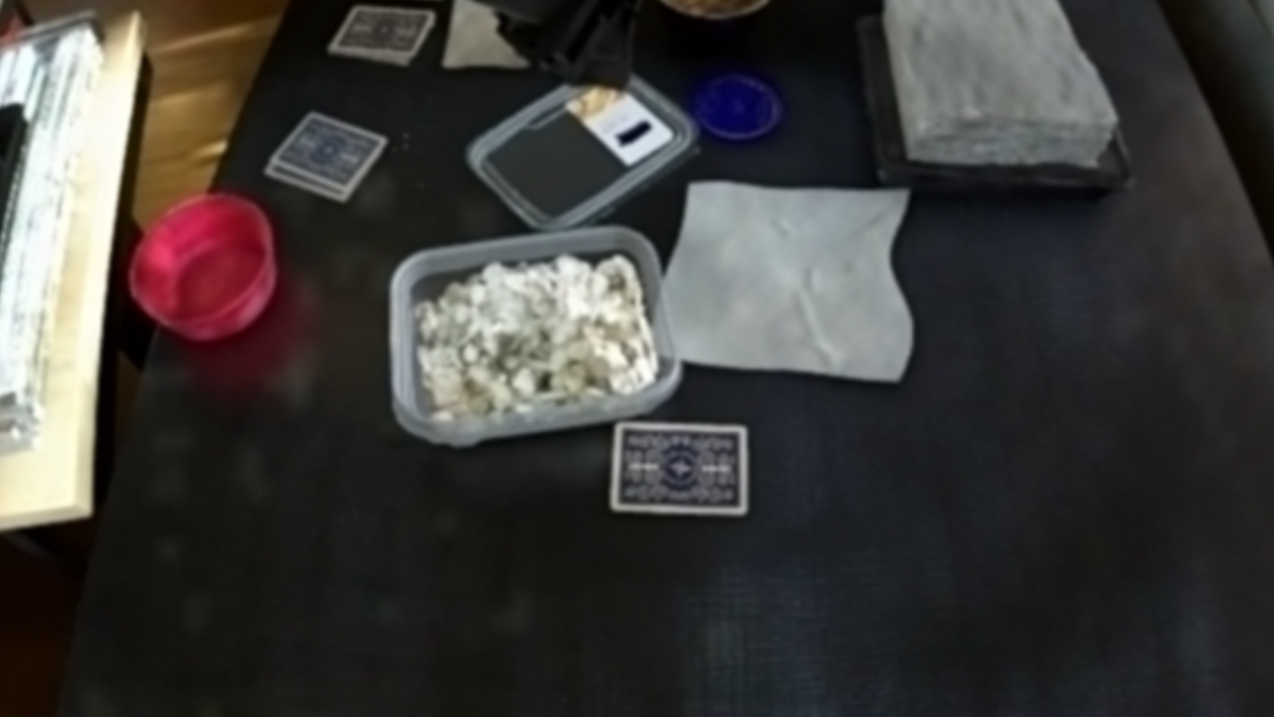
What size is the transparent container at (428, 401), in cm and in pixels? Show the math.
Physical size ≈ 18.1 cm
Edge pixels: (391, 355), (669, 315)
Apparent size = √((669 - 391)² + (355 - 315)²) = 281 px
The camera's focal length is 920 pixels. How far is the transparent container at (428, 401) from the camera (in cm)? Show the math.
Depth = focal length × physical size / apparent size = 920 × 18.1 / 281 = 59.3 cm
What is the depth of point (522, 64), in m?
0.815
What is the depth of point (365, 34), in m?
0.844
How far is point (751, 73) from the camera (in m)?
0.809
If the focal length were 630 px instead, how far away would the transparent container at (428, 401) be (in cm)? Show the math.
Depth = focal length × physical size / apparent size = 630 × 18.1 / 281 = 40.6 cm
